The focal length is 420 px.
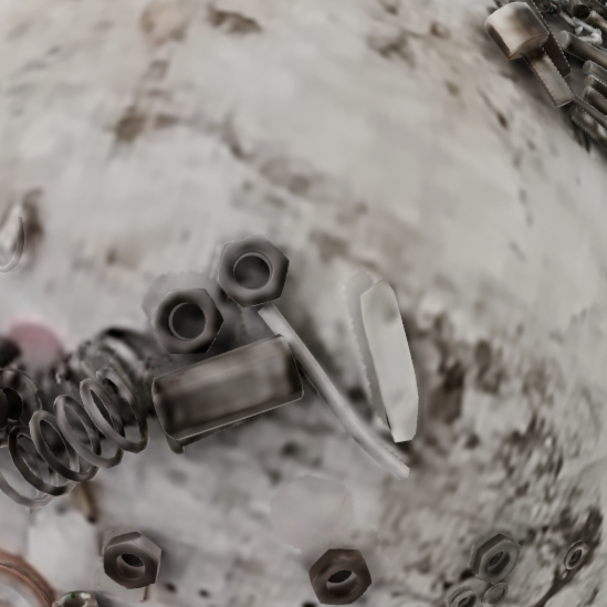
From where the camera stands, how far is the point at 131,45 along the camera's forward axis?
0.09m

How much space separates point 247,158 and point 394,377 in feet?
0.19

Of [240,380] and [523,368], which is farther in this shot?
[523,368]

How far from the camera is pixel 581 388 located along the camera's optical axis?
10.2 cm

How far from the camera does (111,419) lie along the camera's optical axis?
0.08m

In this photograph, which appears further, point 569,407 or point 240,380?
point 569,407

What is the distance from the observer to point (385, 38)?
0.10 meters

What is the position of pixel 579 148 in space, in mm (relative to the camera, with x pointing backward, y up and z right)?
(-104, 50, 85)

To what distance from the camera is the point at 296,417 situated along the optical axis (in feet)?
0.29

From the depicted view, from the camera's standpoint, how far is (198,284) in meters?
0.09

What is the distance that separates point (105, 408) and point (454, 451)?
0.275ft

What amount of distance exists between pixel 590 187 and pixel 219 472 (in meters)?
0.13

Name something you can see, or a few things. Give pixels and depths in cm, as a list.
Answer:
- hex nut (274, 291): 8.3 cm
- big headed bolt (516, 39): 9.0 cm
- grey nut (506, 564): 9.2 cm

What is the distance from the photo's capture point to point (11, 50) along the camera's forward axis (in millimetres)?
82

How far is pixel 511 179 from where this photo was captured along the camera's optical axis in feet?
0.33

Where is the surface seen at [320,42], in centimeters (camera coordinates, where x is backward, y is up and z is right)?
(-9.3, 6.7, 0.7)

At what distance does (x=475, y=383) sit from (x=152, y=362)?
7.6 cm
